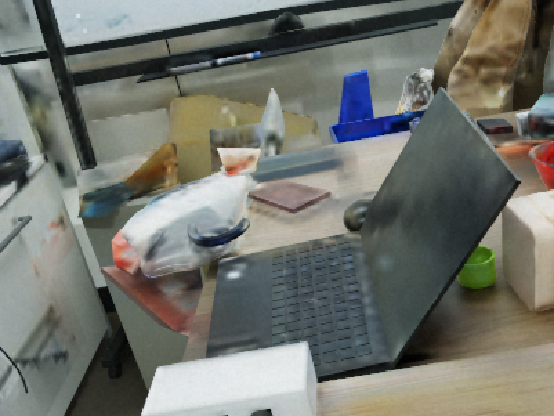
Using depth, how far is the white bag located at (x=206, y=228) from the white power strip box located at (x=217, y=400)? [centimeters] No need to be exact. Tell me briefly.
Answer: My estimate is 45 cm.
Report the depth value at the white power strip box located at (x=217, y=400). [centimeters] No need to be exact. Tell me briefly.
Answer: The camera is 65 cm from the white power strip box located at (x=217, y=400).
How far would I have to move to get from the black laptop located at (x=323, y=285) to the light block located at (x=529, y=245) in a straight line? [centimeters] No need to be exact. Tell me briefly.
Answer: Looks like 25 cm.
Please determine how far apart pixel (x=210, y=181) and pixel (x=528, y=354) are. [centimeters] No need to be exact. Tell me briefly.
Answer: Estimated: 67 cm.
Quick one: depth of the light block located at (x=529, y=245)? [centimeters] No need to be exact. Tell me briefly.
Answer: Looks like 79 cm.
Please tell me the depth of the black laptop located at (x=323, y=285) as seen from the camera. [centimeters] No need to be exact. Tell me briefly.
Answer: Roughly 94 cm.
